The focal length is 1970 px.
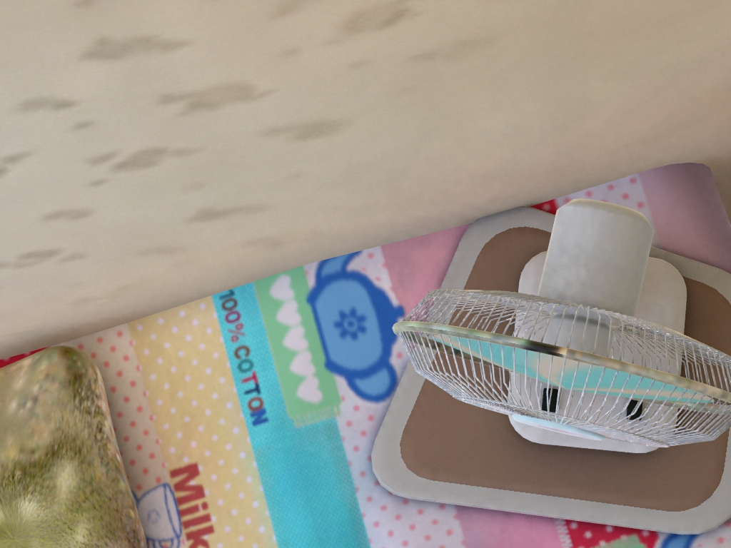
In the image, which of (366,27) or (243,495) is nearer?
(366,27)

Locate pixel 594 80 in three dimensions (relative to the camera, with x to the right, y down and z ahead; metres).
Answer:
(0.218, -0.184, 1.875)

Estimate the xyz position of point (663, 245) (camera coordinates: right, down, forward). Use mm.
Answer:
(332, -32, 2196)

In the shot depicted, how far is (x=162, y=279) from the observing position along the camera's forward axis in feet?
6.965

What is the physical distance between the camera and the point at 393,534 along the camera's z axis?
2.145 metres

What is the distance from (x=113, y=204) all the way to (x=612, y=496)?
646mm

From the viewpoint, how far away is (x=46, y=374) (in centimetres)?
216.2

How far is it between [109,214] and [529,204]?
21.45 inches

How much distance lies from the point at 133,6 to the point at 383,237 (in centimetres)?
77.7

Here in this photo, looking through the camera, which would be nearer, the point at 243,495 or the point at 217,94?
the point at 217,94

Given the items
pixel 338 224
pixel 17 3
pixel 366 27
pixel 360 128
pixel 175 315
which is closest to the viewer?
pixel 17 3

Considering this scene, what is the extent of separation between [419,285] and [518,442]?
21.1cm

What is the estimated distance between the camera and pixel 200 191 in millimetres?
1885

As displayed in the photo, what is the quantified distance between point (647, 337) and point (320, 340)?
16.18 inches

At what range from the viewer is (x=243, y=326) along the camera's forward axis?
87.20 inches

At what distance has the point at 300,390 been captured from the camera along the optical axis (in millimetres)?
2184

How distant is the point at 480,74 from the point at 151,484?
68.5 centimetres

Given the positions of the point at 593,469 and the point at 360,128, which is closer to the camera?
the point at 360,128

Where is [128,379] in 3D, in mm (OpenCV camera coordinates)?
(-268, 119, 2236)

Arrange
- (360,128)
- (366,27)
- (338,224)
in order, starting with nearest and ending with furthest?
(366,27) → (360,128) → (338,224)

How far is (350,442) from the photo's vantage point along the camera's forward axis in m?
2.174

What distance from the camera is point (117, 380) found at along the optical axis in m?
2.239

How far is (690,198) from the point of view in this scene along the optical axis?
2.204 m
